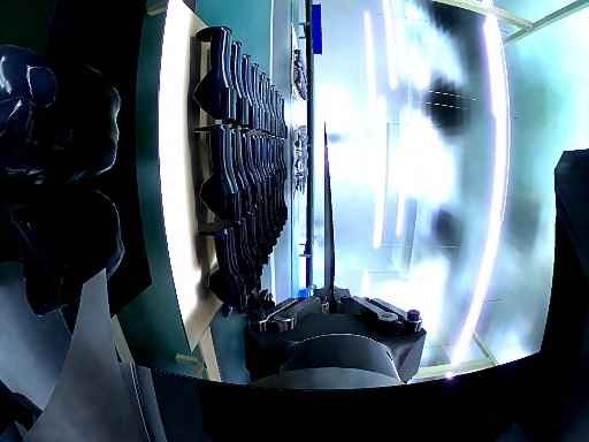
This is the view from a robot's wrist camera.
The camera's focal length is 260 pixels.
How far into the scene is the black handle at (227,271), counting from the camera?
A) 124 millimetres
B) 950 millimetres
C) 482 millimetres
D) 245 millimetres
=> D
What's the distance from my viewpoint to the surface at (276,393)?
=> 15 millimetres
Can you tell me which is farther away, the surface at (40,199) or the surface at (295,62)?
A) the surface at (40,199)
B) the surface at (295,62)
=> B
